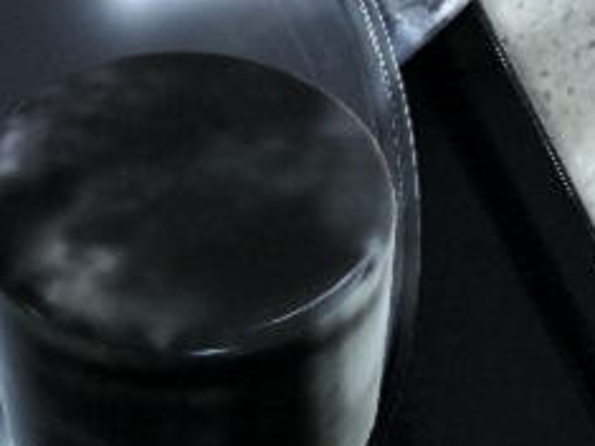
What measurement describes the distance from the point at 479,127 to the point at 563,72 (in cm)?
6.9

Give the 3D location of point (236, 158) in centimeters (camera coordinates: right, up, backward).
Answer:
(-0.5, 0.5, -11.3)

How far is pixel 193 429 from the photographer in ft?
0.35

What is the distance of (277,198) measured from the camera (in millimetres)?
110

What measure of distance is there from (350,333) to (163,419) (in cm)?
1.5

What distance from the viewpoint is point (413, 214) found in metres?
0.33

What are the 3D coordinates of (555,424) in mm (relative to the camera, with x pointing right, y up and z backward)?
(71, -56, -402)

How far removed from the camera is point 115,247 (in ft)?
0.35

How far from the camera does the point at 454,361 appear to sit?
15.83 inches

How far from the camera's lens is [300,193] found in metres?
0.11

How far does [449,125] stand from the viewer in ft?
1.32

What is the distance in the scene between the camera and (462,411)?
0.40 meters

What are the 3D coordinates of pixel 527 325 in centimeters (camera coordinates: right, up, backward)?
(6.4, -2.9, -40.3)

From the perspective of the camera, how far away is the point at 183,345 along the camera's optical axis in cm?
10.0
